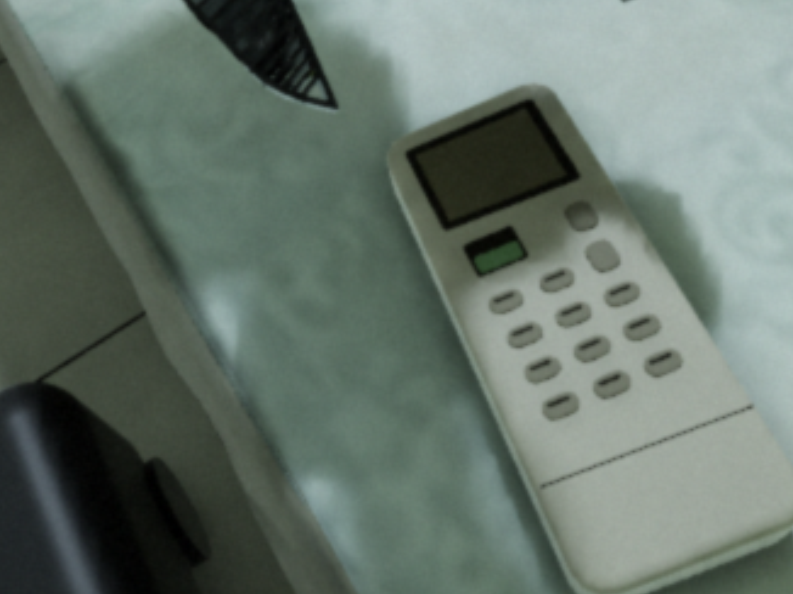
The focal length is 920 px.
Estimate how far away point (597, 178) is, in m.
0.257
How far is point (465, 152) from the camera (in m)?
0.271
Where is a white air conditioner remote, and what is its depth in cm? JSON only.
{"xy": [516, 205], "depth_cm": 25.8}
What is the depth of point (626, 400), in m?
0.223
